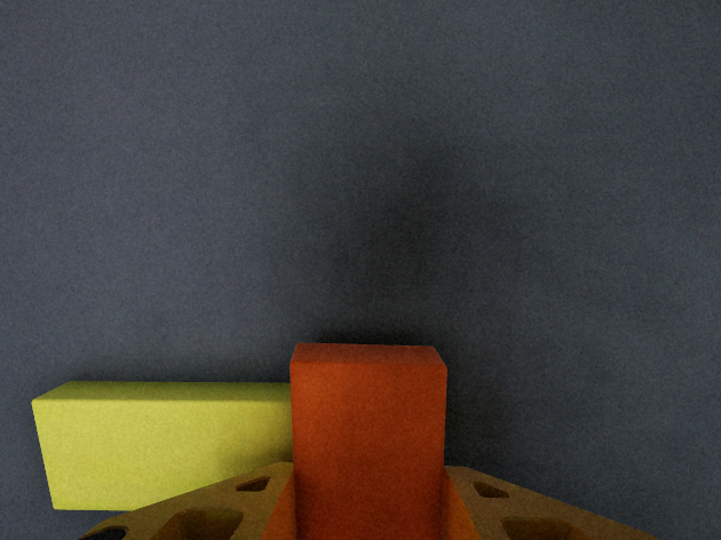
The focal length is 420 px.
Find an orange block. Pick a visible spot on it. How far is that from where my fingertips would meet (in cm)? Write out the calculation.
Where the fingertips would meet: pixel (367, 483), depth ≈ 9.0 cm
Orange block: pixel (359, 539), depth ≈ 8.6 cm
Ahead = object depth - fingertip depth = 8.6 - 9.0 = -0.4 cm
Right of the fingertips ≈ -0.2 cm
Down from the fingertips ≈ 0.9 cm
Distance = √(ahead² + right² + down²) = √((-0.4)² + (-0.2)² + 0.9²) = 1.0 cm
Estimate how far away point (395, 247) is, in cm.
9.9
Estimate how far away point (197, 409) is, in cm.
9.6
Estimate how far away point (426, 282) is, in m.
0.100
